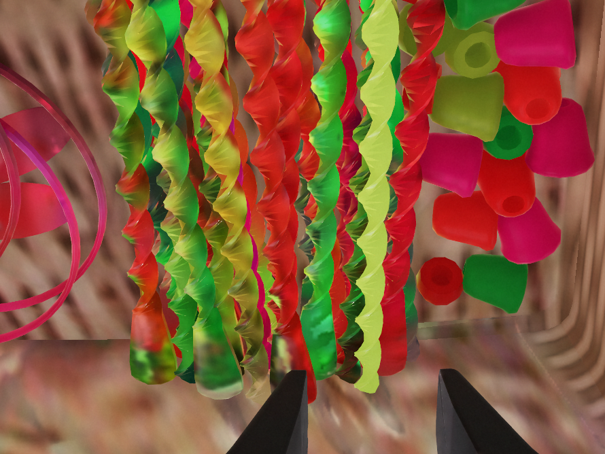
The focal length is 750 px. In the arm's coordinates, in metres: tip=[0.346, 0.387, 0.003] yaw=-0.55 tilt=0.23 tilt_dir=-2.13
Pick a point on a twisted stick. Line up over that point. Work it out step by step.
Twisted stick: at (257, 41)
Spot straight below the gripper: (363, 100)
Gap right in the picture ≈ -0.028 m
Gap up in the picture ≈ 0.019 m
Picture right, in the arm's axes = (cos(yaw), sin(yaw)) = (cos(-0.55), sin(-0.55)) = (0.853, -0.523)
Picture up, in the arm's axes = (-sin(yaw), cos(yaw)) = (0.523, 0.853)
Move = gap right × picture right + gap up × picture up = -0.028 × (0.853, -0.523) + 0.019 × (0.523, 0.853) = (-0.014, 0.031) m
Goal = tip + move = (0.346, 0.387) + (-0.014, 0.031) = (0.332, 0.418) m
Distance to move = √((-0.014)² + 0.031²) = 0.034 m
Lined up to begin with (within 0.02 m)? 0.034 ≥ 0.02, so no
